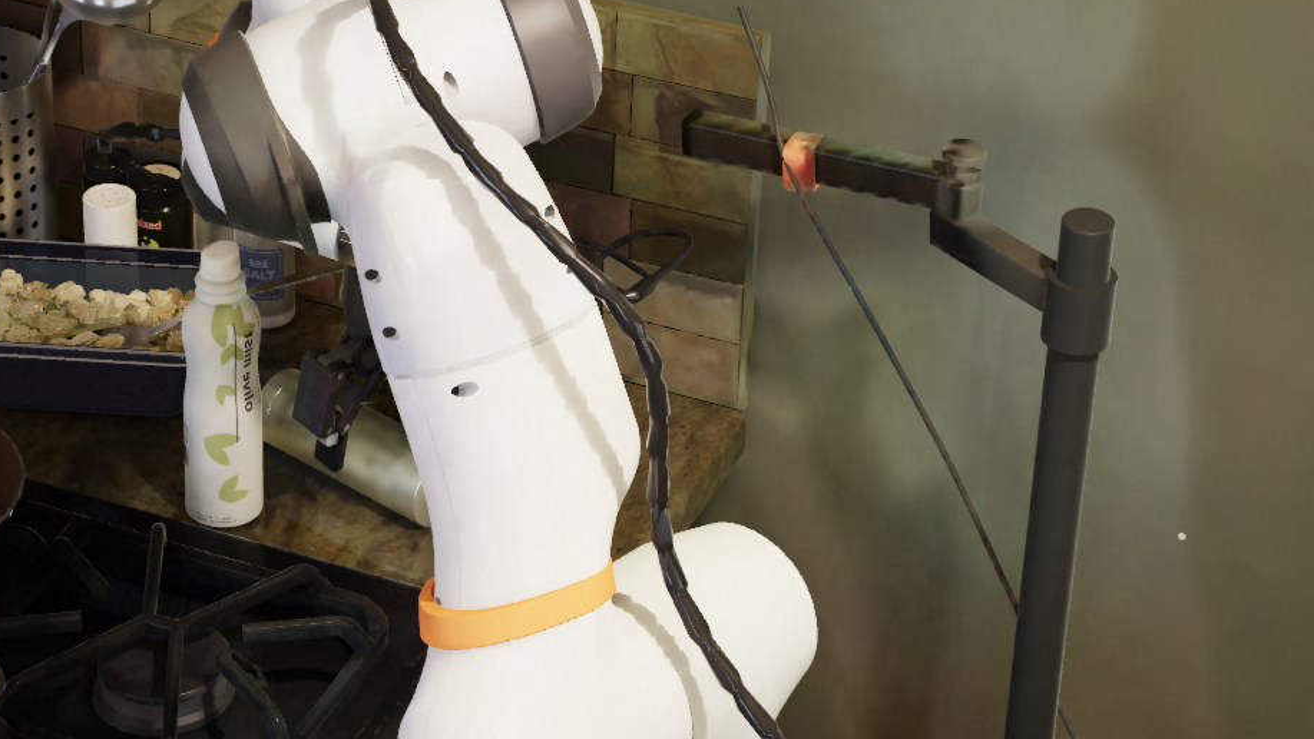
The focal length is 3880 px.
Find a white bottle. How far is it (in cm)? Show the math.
Location: (225, 476)
Edges: (183, 398), (262, 397)
Apparent size = sqrt((262 - 183)**2 + (398 - 397)**2) = 79 px
Physical size ~ 5.1 cm
Depth = focal length * physical size / apparent size = 3880 * 5.1 / 79 = 250.5 cm
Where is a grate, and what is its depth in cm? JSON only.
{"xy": [328, 597], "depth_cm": 246.3}
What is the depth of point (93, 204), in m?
2.767
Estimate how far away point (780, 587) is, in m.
1.979
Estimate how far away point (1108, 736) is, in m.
2.756
